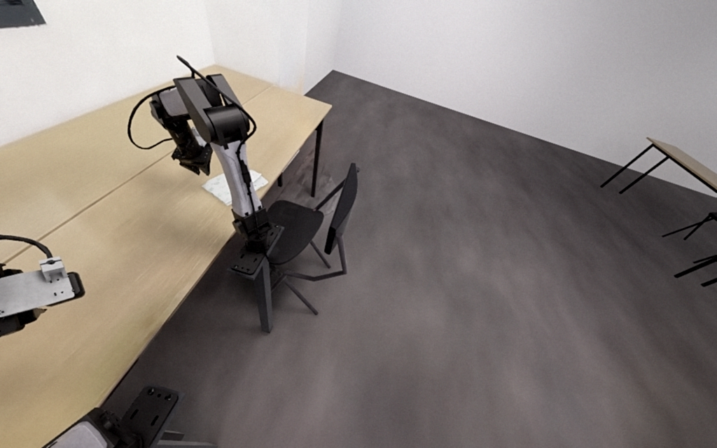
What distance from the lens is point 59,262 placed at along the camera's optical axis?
0.35m

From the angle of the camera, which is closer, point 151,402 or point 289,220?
point 151,402

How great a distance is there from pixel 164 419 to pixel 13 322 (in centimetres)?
29.2

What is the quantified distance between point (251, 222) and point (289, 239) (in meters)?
0.52

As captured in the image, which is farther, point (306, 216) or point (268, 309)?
point (306, 216)

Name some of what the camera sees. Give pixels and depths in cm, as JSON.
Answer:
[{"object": "chair", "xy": [297, 239], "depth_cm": 118.3}]

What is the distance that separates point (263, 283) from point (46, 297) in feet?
1.85

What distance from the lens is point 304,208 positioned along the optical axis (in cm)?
132.9

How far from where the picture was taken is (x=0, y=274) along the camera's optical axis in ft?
1.11

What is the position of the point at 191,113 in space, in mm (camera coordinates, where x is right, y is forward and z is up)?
(-339, 495, 224)

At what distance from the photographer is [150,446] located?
44.4 centimetres

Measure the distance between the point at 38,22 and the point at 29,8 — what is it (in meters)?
0.03

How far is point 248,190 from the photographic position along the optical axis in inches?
24.01

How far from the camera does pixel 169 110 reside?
0.60m

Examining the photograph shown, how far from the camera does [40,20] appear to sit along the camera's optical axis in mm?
804

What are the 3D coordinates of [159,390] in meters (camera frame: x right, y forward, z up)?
(-0.398, 0.489, -0.335)

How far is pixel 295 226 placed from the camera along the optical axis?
48.61 inches

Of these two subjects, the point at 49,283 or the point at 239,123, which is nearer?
the point at 49,283
